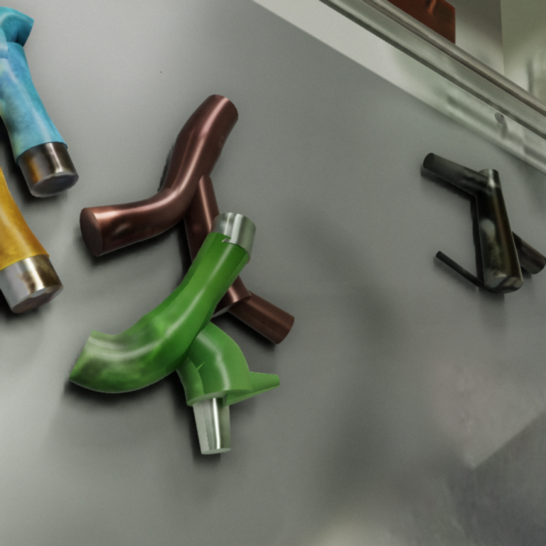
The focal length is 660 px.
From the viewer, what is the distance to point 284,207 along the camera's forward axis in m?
0.398

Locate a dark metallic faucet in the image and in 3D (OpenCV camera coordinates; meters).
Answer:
(495, 223), at (0.157, -0.035, 0.464)

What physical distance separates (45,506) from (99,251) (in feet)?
0.375

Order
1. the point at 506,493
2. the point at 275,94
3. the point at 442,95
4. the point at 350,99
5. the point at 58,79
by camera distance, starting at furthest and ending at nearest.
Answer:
the point at 442,95 → the point at 350,99 → the point at 275,94 → the point at 506,493 → the point at 58,79

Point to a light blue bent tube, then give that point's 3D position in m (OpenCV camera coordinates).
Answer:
(23,114), at (-0.117, -0.074, 0.308)

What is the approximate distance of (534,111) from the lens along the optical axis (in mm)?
599

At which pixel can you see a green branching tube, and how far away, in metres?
[180,314], 0.296 metres

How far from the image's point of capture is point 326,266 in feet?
1.300

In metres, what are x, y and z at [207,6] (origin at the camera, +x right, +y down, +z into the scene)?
(-0.043, -0.175, 0.432)

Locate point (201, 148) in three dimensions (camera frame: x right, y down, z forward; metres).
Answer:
(-0.038, -0.066, 0.350)

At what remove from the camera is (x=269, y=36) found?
0.451 m

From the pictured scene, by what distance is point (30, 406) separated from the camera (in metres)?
0.282

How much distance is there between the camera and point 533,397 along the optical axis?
0.444 meters

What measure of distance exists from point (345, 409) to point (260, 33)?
258 millimetres

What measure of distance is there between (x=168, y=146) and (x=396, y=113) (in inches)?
7.75

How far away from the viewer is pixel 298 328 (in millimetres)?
368

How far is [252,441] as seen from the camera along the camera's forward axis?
1.073ft

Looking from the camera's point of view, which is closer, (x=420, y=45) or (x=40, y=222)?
(x=40, y=222)

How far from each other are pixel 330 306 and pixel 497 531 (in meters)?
0.163

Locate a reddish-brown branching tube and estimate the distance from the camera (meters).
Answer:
(97, 230), 0.307 meters

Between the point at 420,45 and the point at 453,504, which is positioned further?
the point at 420,45
